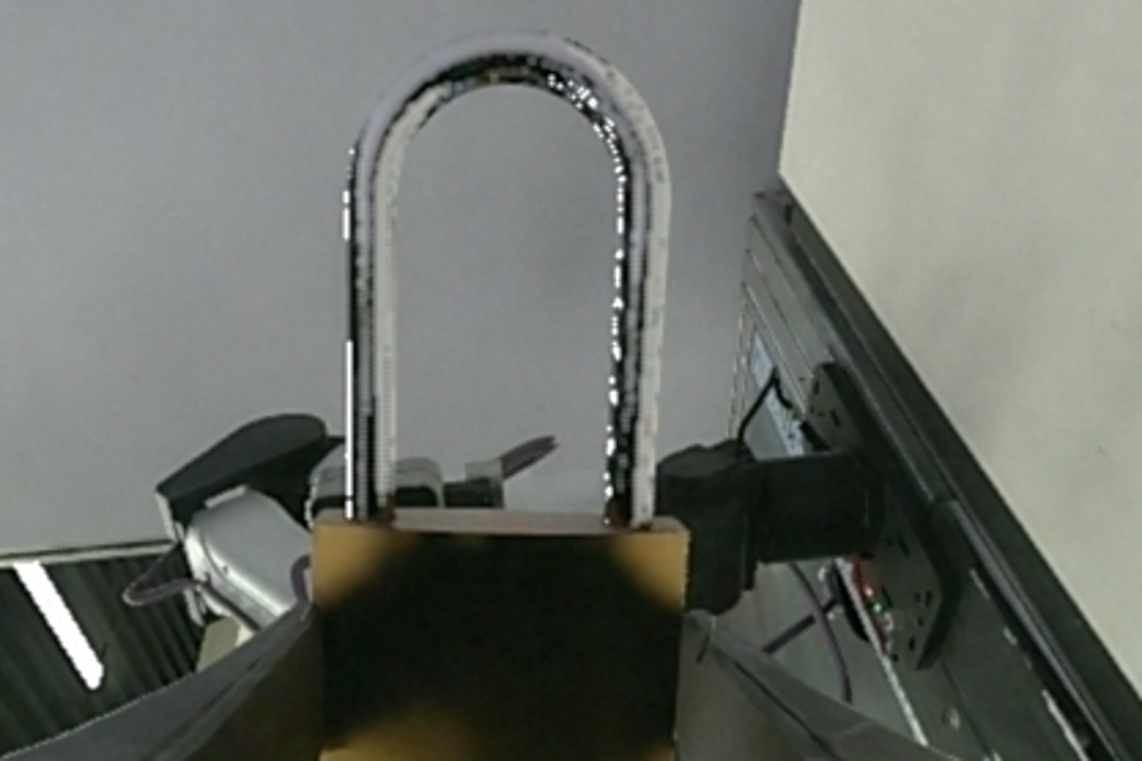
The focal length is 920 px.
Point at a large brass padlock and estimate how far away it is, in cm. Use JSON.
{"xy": [464, 666], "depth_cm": 13.9}
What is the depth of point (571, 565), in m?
0.136
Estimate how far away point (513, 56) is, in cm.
12.7
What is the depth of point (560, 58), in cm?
12.7
